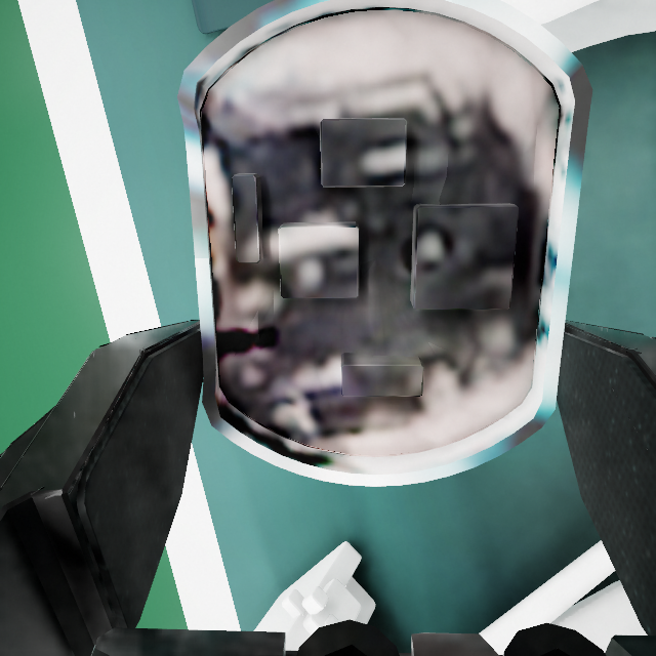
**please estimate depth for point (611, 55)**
It's 8.1 inches away.

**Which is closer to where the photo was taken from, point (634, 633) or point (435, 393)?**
Point (435, 393) is closer to the camera.

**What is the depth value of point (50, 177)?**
Point (50, 177) sits about 12.9 inches away.

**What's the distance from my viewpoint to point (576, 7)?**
Maybe 6.0 inches.

